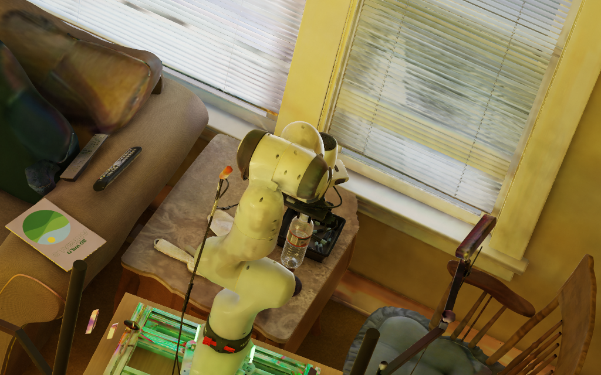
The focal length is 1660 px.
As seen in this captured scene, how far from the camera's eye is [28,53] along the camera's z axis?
483.9cm

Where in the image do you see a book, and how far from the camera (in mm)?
(56,235), 4489 mm

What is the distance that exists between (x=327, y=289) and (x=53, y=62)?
1043 mm

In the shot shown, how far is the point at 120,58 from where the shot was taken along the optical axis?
4.820 meters

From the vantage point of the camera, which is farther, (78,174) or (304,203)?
(78,174)

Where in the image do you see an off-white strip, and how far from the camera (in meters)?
(181, 255), 4.712 meters

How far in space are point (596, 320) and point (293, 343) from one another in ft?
3.219

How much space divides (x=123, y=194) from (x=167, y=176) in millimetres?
212

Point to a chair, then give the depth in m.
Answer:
(573,297), 4.545 m

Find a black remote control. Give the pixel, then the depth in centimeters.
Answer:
(137, 151), 471.3 centimeters

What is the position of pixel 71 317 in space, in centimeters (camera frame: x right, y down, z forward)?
(-51.6, 29.5, 375.1)

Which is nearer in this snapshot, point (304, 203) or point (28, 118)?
point (304, 203)

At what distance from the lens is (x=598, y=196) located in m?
4.782

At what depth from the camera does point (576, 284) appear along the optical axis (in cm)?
455.3

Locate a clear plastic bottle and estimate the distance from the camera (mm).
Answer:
(296, 238), 4515 mm

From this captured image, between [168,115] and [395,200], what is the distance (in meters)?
0.760

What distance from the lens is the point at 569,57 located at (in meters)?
4.505

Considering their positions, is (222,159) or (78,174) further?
(222,159)

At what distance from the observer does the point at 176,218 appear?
4.823m

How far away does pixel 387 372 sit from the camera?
406.3 centimetres

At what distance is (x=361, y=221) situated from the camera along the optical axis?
5253 mm

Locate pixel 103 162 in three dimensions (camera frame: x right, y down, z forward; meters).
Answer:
(-0.559, -0.071, 4.723)
